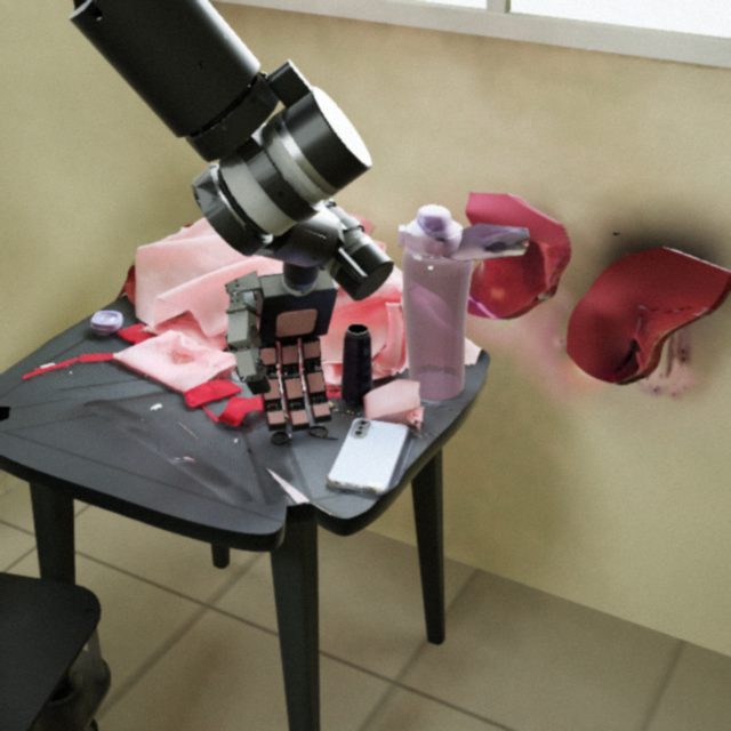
**Question:** how far between the black thread spool located at <359, 367> and the folded red fabric offcut located at <243, 406>
Report lengths in m.
**Answer:** The folded red fabric offcut located at <243, 406> lies at a distance from the black thread spool located at <359, 367> of about 0.19 m.

**Question:** Find the distance between the point at <367, 374> and the camera. Report lengths in m.
**Answer:** The point at <367, 374> appears at a camera distance of 1.76 m.

**Question:** How far is the smartphone located at <383, 448> from where the picture was taken (m)?
**Answer:** The range from the camera to the smartphone located at <383, 448> is 1.67 m.

**Question:** distance from camera to the purple water bottle located at <438, 360> (m)?
**Answer:** The estimated depth of the purple water bottle located at <438, 360> from the camera is 1.77 m.

**Question:** dist the smartphone located at <383, 448> to the pink stitched fabric located at <197, 362> (m)?
**Answer:** The smartphone located at <383, 448> and the pink stitched fabric located at <197, 362> are 0.39 m apart.

**Question:** From this vantage point, how far off is the black thread spool located at <359, 367> (m)?
**Answer:** Seen from the camera, the black thread spool located at <359, 367> lies at a depth of 1.75 m.

**Question:** How far away from the viewer does the point at <186, 523> sit (m)?
**Answer:** The distance between the lens and the point at <186, 523> is 1.55 m.

